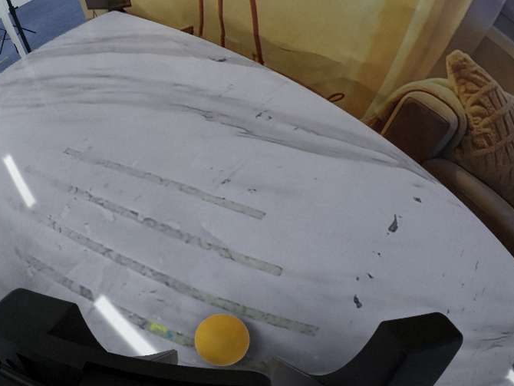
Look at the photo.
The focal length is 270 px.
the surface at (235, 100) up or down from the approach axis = up
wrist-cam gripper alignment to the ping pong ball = 0.2 cm left, 0.1 cm up
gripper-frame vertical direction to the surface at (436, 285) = down
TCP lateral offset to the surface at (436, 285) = 21.8 cm right
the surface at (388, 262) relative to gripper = 15.7 cm right, 0.8 cm up, 9.8 cm forward
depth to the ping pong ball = 16.0 cm
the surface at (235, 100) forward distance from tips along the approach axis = 25.2 cm
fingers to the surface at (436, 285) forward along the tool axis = 7.6 cm
